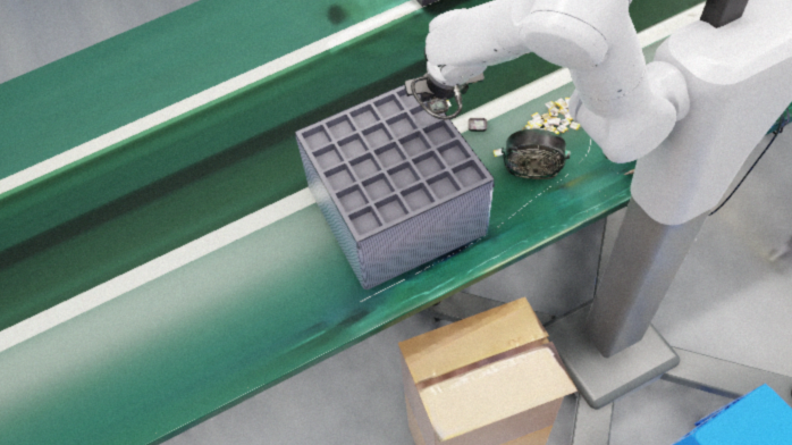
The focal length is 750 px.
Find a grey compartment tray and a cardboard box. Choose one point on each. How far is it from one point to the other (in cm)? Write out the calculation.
Grey compartment tray: at (411, 176), depth ≈ 144.6 cm
Cardboard box: at (496, 358), depth ≈ 158.0 cm
Offset across the image ≈ 43.4 cm
Depth offset = 158.0 − 144.6 = 13.4 cm
Distance = √(offset across the image² + depth offset²) = √(43.4² + 13.4²) = 45.4 cm
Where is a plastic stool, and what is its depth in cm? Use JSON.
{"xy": [764, 436], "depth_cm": 154.7}
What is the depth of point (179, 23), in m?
2.098
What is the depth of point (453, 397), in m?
1.532
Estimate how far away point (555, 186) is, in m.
1.602
